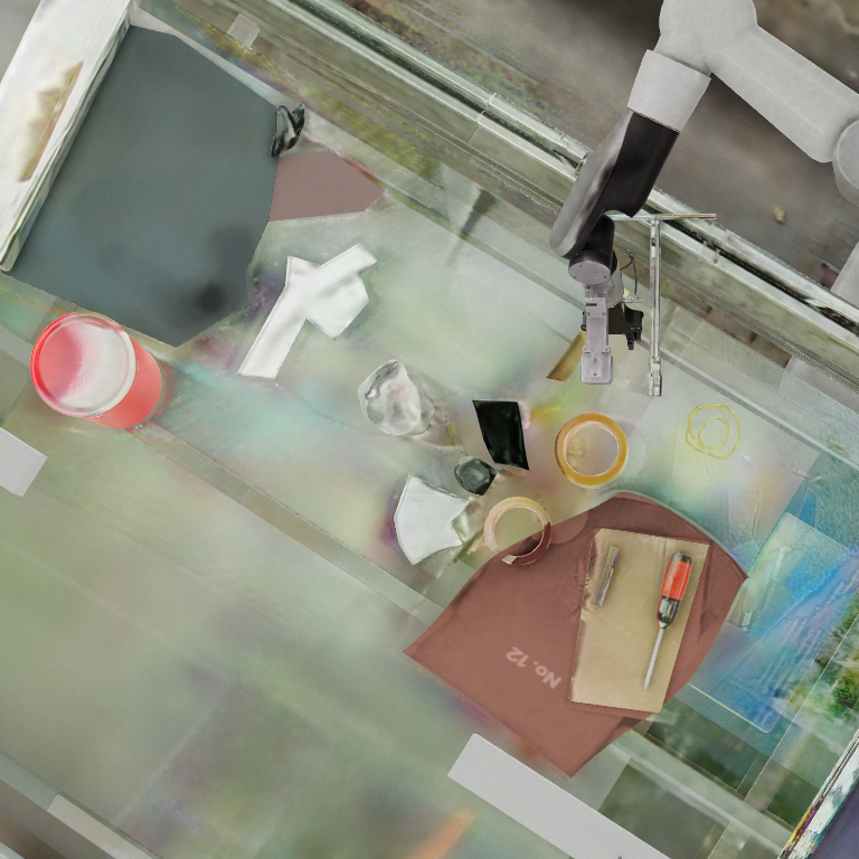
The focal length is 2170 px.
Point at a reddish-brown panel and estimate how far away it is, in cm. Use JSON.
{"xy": [314, 192], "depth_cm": 335.2}
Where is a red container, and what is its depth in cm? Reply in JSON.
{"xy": [88, 357], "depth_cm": 315.3}
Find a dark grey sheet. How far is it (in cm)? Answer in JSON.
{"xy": [189, 172], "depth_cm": 337.9}
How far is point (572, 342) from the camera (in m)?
3.272
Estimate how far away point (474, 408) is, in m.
3.261
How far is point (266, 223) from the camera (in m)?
3.353
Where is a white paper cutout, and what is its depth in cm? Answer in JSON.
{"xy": [310, 288], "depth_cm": 333.4}
